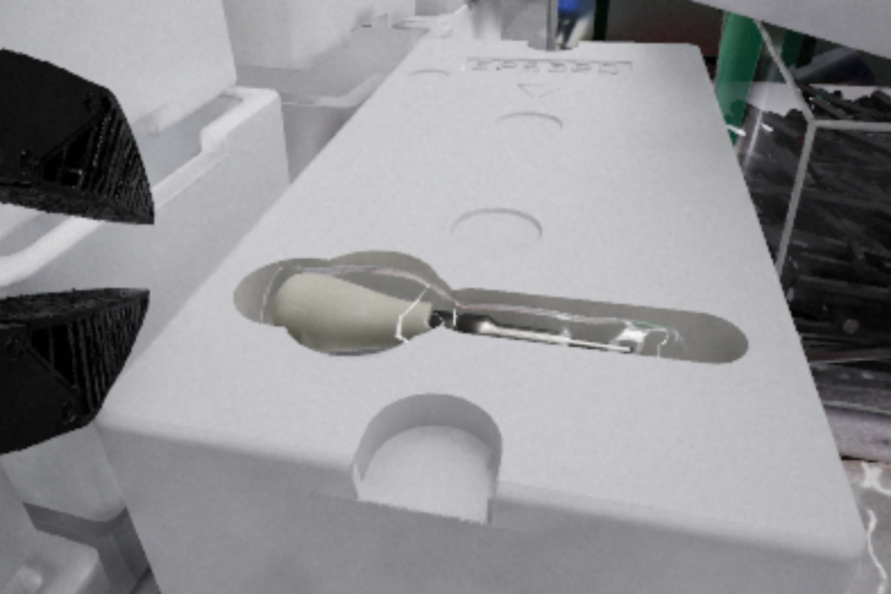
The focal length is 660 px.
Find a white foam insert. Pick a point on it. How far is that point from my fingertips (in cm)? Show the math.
Where the fingertips would meet: pixel (135, 256), depth ≈ 19.5 cm
White foam insert: pixel (506, 300), depth ≈ 18.9 cm
Ahead = object depth - fingertip depth = 18.9 - 19.5 = -0.6 cm
Right of the fingertips ≈ 10.8 cm
Down from the fingertips ≈ 1.2 cm
Total distance = √(ahead² + right² + down²) = √((-0.6)² + 10.8² + 1.2²) = 10.9 cm
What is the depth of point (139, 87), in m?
0.244
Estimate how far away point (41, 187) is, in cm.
12.8
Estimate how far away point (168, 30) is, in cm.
25.7
